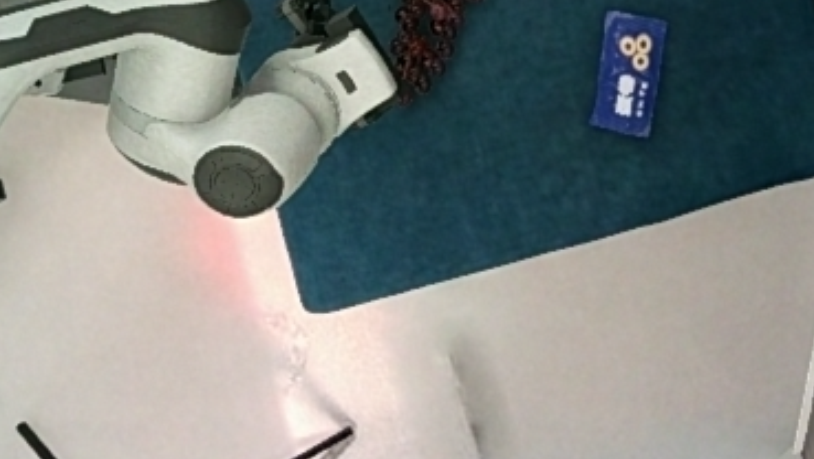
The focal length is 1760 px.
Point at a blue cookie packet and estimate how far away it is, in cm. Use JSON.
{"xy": [625, 80], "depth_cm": 183.4}
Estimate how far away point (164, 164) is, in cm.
145.1
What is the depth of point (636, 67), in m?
1.834
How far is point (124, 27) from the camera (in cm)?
137.2
